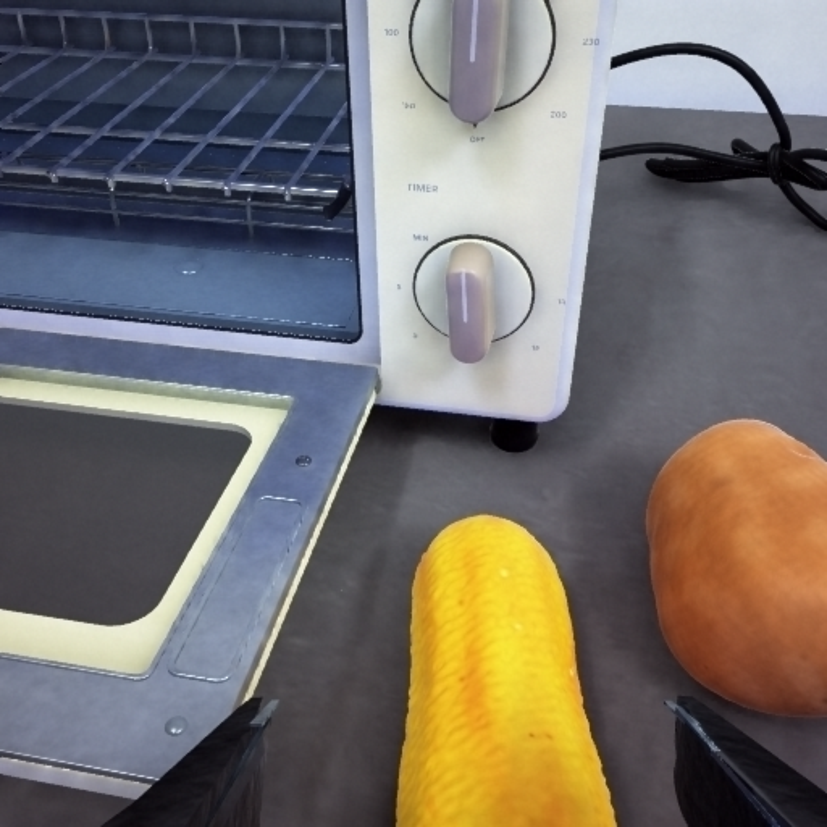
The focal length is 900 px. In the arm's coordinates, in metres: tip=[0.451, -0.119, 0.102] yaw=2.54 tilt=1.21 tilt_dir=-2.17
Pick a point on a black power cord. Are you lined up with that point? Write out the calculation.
Black power cord: pixel (780, 167)
Spot straight below the gripper: (465, 810)
Gap right in the image ≈ 0.181 m
Gap up in the image ≈ 0.355 m
Image right, in the arm's axes = (cos(yaw), sin(yaw)) = (cos(2.54), sin(2.54)) = (-0.824, 0.566)
Image up, in the arm's axes = (-sin(yaw), cos(yaw)) = (-0.566, -0.824)
Move = gap right × image right + gap up × image up = 0.181 × (-0.824, 0.566) + 0.355 × (-0.566, -0.824) = (-0.350, -0.190) m
Goal = tip + move = (0.451, -0.119) + (-0.350, -0.190) = (0.101, -0.309) m
Length of the move = √((-0.350)² + (-0.190)²) = 0.398 m
Lined up (within 0.02 m)? 0.398 ≥ 0.02, so no
